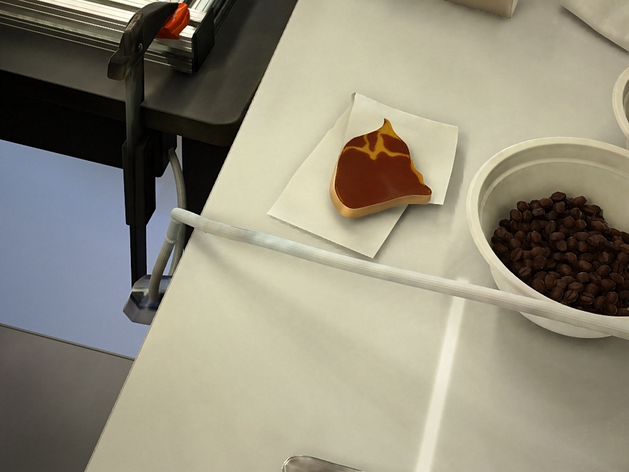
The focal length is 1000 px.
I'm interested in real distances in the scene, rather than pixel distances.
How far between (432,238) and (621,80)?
18.4cm

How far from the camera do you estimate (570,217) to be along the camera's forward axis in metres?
0.653

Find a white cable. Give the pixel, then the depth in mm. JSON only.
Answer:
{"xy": [364, 266], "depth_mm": 579}

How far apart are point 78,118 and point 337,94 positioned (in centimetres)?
29.5

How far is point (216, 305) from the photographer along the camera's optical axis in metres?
0.620

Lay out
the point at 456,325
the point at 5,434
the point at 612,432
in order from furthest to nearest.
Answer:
1. the point at 5,434
2. the point at 456,325
3. the point at 612,432

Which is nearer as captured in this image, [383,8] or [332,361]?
[332,361]

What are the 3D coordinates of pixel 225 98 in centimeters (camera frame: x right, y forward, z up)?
(-7.2, 80.8, 11.1)

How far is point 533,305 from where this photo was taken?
1.736 ft

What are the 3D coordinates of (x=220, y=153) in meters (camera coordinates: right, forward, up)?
(-0.111, 1.184, 0.098)

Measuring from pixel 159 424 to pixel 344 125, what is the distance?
0.273 metres

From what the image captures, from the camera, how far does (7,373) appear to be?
1573 mm

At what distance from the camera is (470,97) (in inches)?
30.45

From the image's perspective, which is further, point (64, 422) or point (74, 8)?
point (64, 422)

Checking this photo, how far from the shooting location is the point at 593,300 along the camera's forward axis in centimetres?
62.6

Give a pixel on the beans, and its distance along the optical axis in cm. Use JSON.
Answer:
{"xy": [578, 271], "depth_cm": 64.4}

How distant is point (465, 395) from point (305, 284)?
0.123 meters

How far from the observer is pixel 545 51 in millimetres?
820

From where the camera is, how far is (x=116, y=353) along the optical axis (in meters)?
1.614
